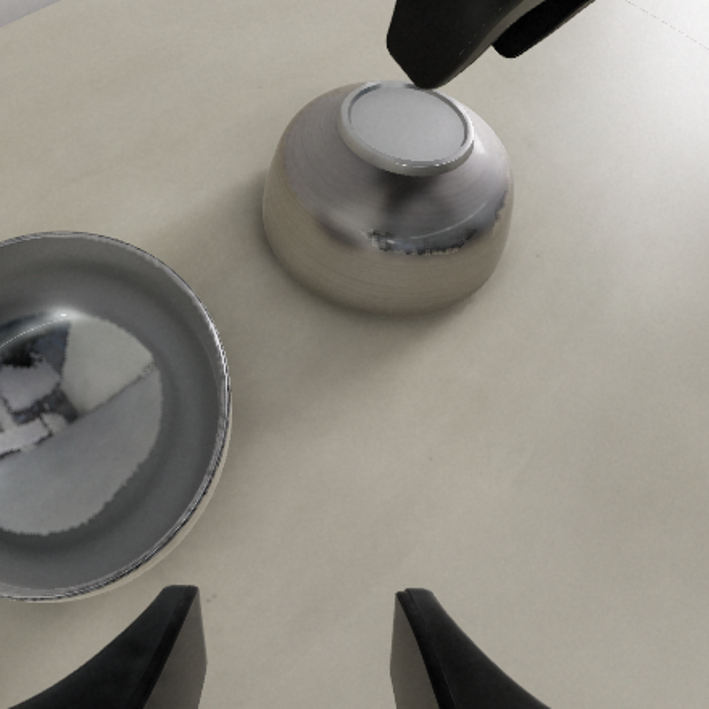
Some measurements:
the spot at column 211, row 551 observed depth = 21.9 cm.
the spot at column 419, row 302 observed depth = 27.1 cm.
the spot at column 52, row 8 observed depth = 38.1 cm.
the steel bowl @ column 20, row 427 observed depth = 21.6 cm.
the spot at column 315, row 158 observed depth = 24.9 cm.
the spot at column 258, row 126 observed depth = 33.3 cm.
